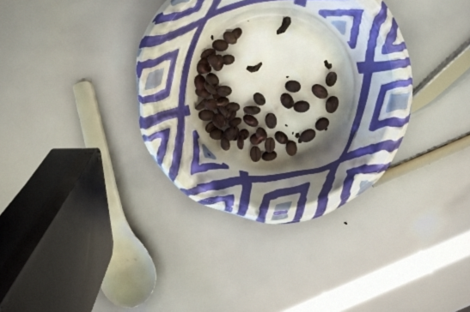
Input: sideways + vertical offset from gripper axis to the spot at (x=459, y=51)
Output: 12.4 centimetres to the right, then 3.4 centimetres down
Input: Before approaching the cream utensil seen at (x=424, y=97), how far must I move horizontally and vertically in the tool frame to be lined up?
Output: 10.4 centimetres to the right, then 6.1 centimetres down
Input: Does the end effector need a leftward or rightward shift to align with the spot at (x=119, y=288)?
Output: left
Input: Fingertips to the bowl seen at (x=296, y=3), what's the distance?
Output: around 20.4 centimetres
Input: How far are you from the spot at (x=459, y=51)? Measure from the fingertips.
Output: around 23.8 centimetres
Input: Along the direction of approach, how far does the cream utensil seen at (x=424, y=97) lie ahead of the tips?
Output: around 19.1 centimetres
